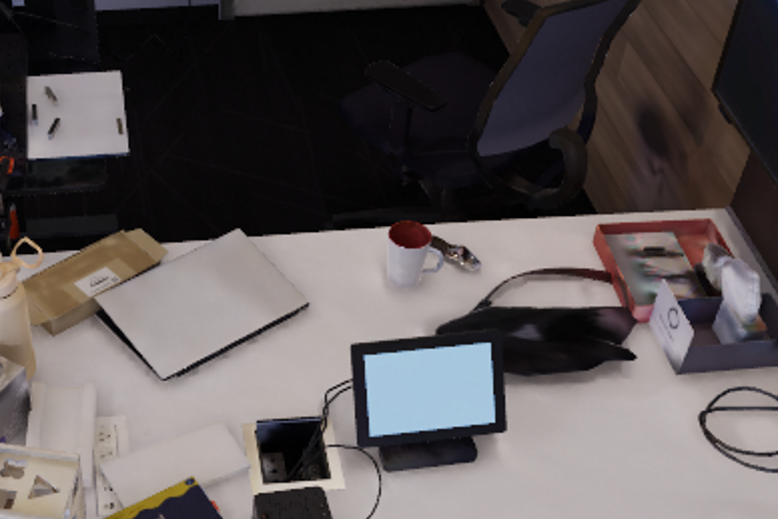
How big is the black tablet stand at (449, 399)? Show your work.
Physical size ≈ 25.8 cm
Opposite edges: (355, 409), (505, 394)
Apparent size = √((505 - 355)² + (409 - 394)²) = 151 px
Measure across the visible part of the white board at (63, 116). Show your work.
Physical size ≈ 19.5 cm
Opposite edges: (28, 119), (123, 113)
Apparent size = √((123 - 28)² + (119 - 113)²) = 95 px
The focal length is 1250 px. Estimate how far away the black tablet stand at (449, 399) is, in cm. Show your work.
Depth = focal length · physical size / apparent size = 1250 · 25.8 / 151 = 213.6 cm
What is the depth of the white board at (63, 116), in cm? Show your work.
Depth = focal length · physical size / apparent size = 1250 · 19.5 / 95 = 256.6 cm
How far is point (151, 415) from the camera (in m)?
2.197
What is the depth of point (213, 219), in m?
3.774
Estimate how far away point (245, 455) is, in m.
2.137
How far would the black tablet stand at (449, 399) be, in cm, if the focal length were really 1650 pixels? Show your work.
Depth = focal length · physical size / apparent size = 1650 · 25.8 / 151 = 281.9 cm
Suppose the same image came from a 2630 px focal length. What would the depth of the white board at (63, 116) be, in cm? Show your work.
Depth = focal length · physical size / apparent size = 2630 · 19.5 / 95 = 539.8 cm
